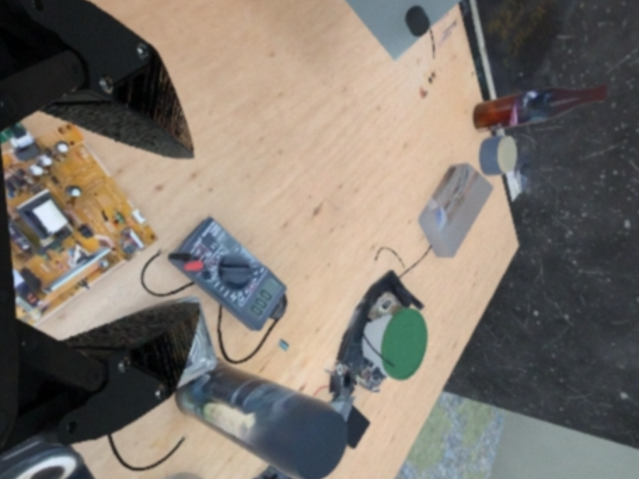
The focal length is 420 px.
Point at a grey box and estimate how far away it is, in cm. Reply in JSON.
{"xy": [457, 200], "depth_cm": 79.0}
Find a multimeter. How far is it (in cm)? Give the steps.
Location: (259, 294)
Edges: (187, 236), (271, 312)
Apparent size = sqrt((271 - 187)^2 + (312 - 236)^2) = 113 px
Real size: about 12.3 cm
Depth = focal length * real size / apparent size = 420 * 12.3 / 113 = 45.7 cm
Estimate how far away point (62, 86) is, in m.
0.10
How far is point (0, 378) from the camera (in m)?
0.07
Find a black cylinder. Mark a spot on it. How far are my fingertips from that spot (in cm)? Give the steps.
Where the fingertips would meet: pixel (194, 232), depth: about 20.0 cm
Black cylinder: pixel (296, 419), depth: about 34.0 cm
Forward = object depth - fingertip depth = 34.0 - 20.0 = 14.0 cm
Right of the fingertips: about 3.3 cm
Down from the fingertips: about 13.4 cm
Straight-line distance = sqrt(forward^2 + right^2 + down^2) = sqrt(14.0^2 + 3.3^2 + 13.4^2) = 19.7 cm
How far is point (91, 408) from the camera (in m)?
0.11
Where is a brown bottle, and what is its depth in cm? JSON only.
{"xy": [500, 111], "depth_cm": 82.7}
